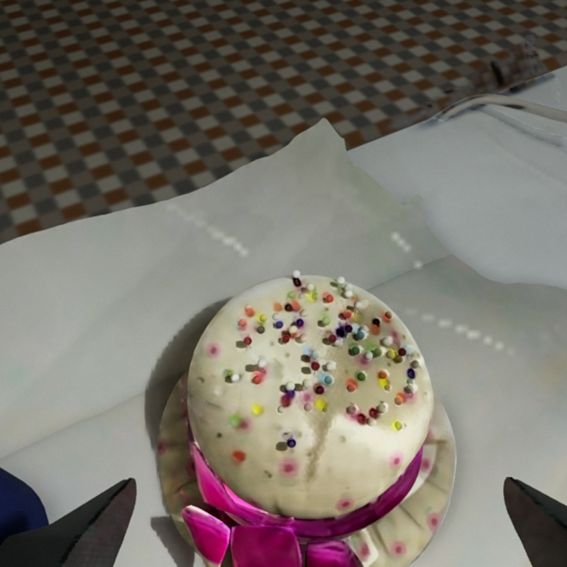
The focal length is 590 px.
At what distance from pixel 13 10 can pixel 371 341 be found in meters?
0.563

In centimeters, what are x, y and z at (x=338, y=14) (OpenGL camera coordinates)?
(5.4, 26.4, -56.4)

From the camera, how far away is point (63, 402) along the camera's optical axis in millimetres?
255

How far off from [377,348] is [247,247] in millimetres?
120

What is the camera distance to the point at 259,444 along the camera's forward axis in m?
0.187

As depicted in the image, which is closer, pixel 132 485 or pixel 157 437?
pixel 132 485

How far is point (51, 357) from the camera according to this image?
0.847 ft

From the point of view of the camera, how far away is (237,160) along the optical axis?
0.432 metres

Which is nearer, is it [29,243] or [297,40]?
[29,243]

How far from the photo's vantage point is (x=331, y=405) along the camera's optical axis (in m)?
0.188

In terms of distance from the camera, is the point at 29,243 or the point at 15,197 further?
the point at 15,197

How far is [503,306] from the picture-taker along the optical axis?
12.05 inches

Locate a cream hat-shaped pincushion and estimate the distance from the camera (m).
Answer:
(316, 443), 0.182 m

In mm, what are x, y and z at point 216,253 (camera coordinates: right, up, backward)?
(-34, 15, -294)

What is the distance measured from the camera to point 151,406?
0.259m

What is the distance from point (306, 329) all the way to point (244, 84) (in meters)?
0.340

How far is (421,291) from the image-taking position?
1.023 ft

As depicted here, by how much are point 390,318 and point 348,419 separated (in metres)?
0.048
